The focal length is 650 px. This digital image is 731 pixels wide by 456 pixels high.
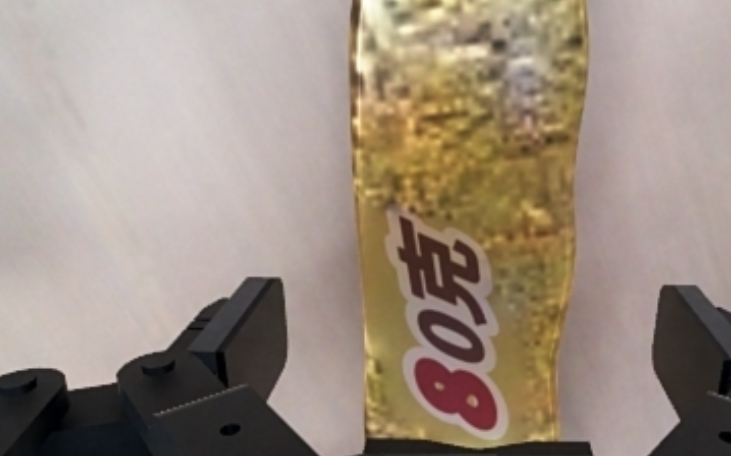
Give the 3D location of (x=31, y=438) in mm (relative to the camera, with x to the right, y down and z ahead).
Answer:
(-45, 29, 96)

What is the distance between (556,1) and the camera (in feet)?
0.484

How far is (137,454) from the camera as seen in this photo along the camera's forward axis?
10.6 centimetres

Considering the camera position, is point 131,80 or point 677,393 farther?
point 131,80

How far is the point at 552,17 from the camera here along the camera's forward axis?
0.149 m

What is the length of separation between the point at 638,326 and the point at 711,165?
6.0 cm

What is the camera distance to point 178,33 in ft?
0.674

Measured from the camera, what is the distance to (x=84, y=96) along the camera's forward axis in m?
0.215

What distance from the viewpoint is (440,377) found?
7.12 inches

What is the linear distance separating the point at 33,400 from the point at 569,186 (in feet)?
0.394

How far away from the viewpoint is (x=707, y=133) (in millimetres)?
191

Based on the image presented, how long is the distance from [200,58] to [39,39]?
0.153 ft

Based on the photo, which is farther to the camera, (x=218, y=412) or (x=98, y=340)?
(x=98, y=340)

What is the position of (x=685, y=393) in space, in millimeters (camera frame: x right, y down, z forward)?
(63, 33, 120)

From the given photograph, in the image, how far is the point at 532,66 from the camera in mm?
153

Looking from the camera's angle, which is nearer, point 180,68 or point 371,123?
point 371,123

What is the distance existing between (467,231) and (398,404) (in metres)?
0.055
